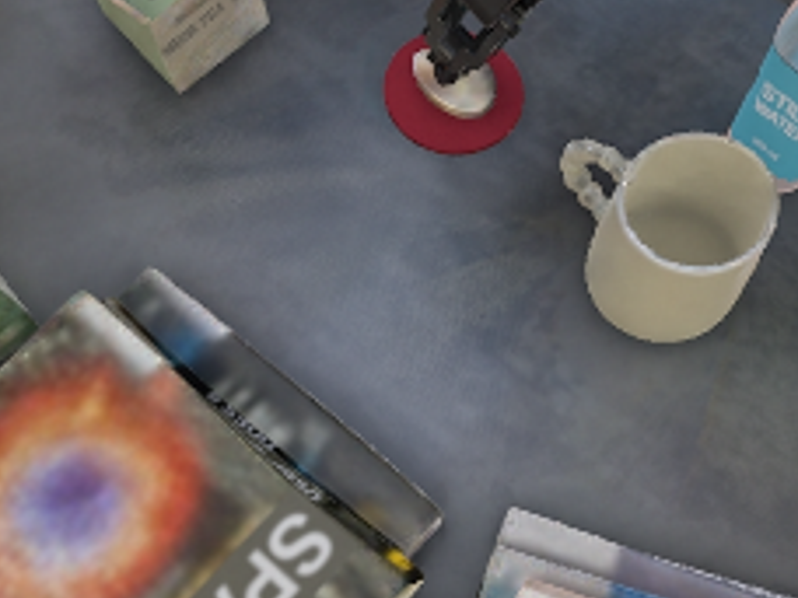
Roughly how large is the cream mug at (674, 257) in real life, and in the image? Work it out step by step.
Real span ≈ 10.9 cm
Endpoints: (667, 137), (680, 338)
Span in the image = √((680 - 667)² + (338 - 137)²) = 201 px
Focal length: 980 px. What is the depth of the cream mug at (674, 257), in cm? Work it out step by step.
Distance = focal length · real span / span in the image = 980 · 10.9 / 201 = 53.1 cm
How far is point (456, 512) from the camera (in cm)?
53.2
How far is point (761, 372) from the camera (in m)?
0.556
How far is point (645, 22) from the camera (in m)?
0.626
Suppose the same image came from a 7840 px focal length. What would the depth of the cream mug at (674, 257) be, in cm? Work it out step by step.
Distance = focal length · real span / span in the image = 7840 · 10.9 / 201 = 425.2 cm
